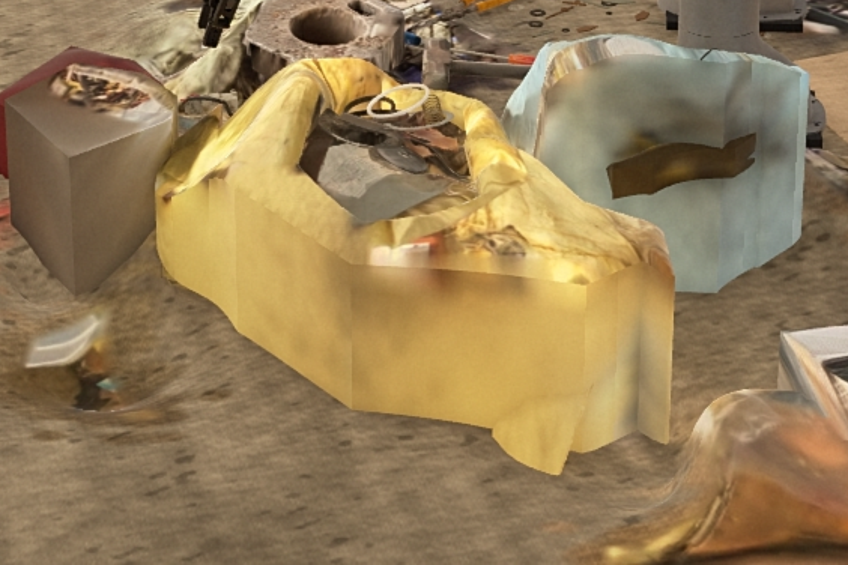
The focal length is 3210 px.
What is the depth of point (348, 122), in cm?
398.7
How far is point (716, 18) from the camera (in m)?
4.363
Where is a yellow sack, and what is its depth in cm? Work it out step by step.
Location: (501, 284)
Edge pixels: (344, 404), (519, 149)
Apparent size = sqrt((519 - 344)^2 + (404 - 149)^2) = 309 px
Actual size ≈ 38.1 cm
Distance from the camera = focal length * actual size / apparent size = 3210 * 38.1 / 309 = 395.8 cm
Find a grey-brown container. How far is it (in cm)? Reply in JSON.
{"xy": [99, 209], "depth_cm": 397.7}
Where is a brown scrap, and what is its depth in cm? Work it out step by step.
Location: (654, 178)
Edge pixels: (609, 179), (754, 149)
Apparent size = sqrt((754 - 609)^2 + (179 - 149)^2) = 148 px
Actual size ≈ 18.8 cm
Distance from the camera = focal length * actual size / apparent size = 3210 * 18.8 / 148 = 407.8 cm
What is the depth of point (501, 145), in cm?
387.0
